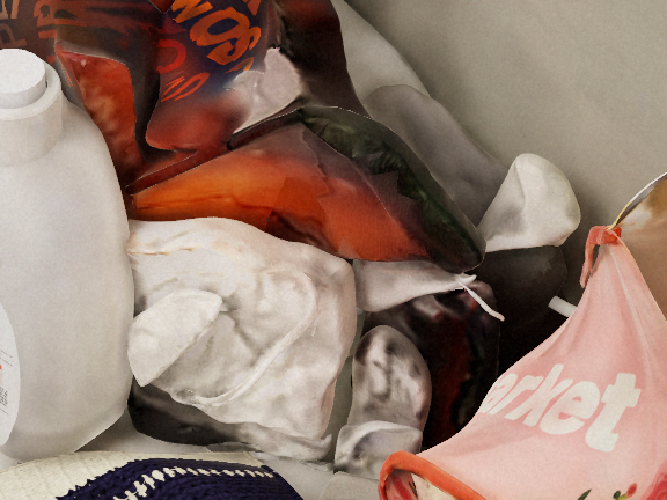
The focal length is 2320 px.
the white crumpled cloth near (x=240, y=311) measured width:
0.14 m
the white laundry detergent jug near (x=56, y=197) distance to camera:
1.38 m
